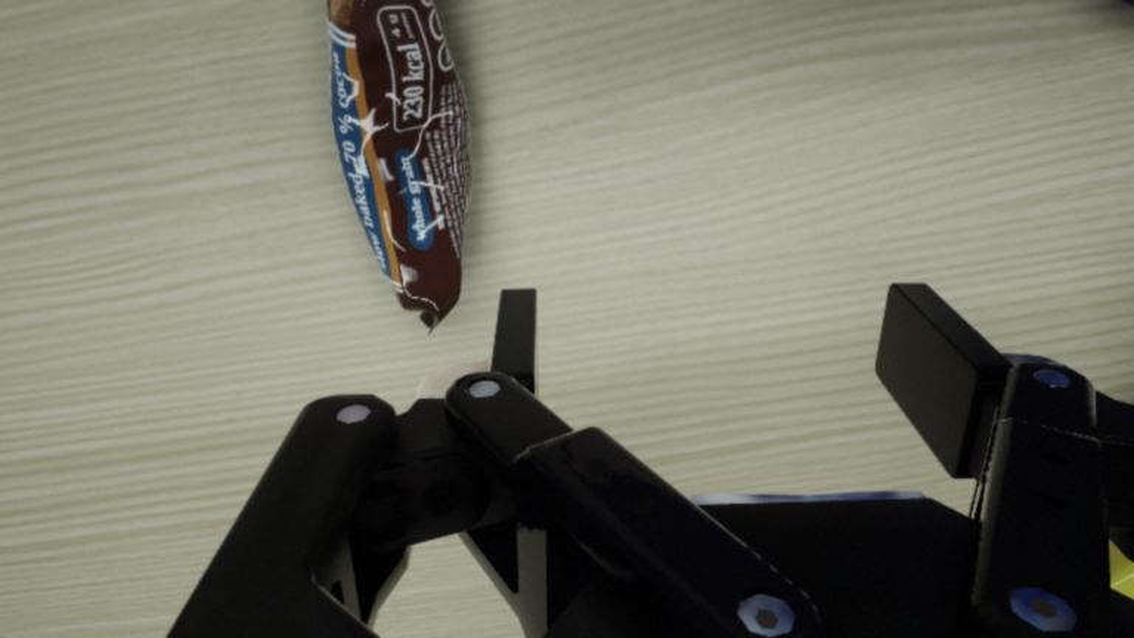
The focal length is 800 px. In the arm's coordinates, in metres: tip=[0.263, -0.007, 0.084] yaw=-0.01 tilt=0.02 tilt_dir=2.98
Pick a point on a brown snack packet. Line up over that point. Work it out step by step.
Brown snack packet: at (411, 195)
Going straight down, the gripper lands at: (656, 183)
Offset right in the picture ≈ -0.076 m
Offset up in the picture ≈ 0.002 m
Picture right, in the arm's axes = (cos(yaw), sin(yaw)) = (cos(-0.01), sin(-0.01)) = (1.000, -0.010)
Picture up, in the arm's axes = (-sin(yaw), cos(yaw)) = (0.010, 1.000)
Move = offset right × picture right + offset up × picture up = -0.076 × (1.000, -0.010) + 0.002 × (0.010, 1.000) = (-0.076, 0.003) m
Target = tip + move = (0.263, -0.007) + (-0.076, 0.003) = (0.187, -0.004) m
Length of the move = √((-0.076)² + 0.003²) = 0.076 m
Lined up already (within 0.02 m)? 0.076 ≥ 0.02, so no
